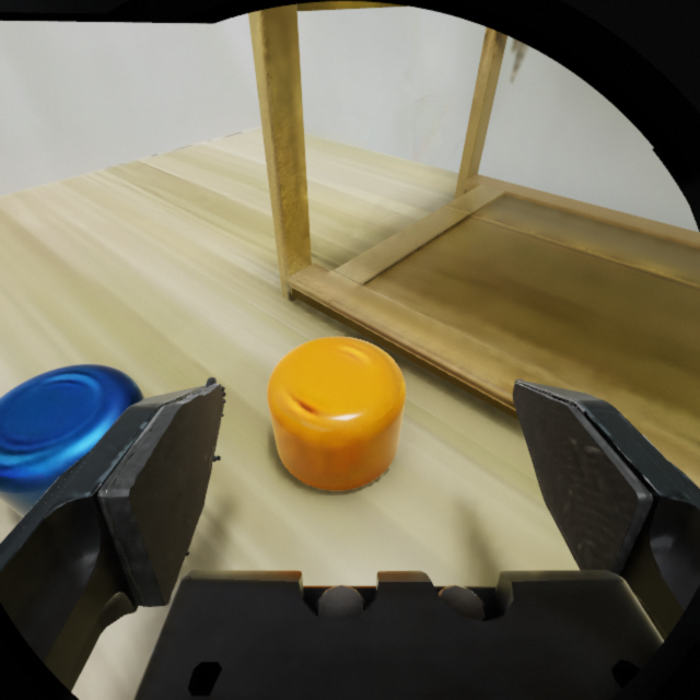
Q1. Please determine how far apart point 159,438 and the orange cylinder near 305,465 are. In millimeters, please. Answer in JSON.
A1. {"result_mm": 78}

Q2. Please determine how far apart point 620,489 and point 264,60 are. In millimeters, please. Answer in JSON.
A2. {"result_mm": 191}

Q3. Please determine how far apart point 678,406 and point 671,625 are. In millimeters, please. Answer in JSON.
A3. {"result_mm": 139}

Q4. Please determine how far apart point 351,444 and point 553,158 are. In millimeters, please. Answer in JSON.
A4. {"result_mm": 347}

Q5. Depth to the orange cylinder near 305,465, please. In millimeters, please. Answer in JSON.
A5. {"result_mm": 144}

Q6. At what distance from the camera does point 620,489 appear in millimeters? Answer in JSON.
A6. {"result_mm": 65}

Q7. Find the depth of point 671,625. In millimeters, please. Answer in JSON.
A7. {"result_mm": 57}

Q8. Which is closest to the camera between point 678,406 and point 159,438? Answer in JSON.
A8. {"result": "point 159,438"}

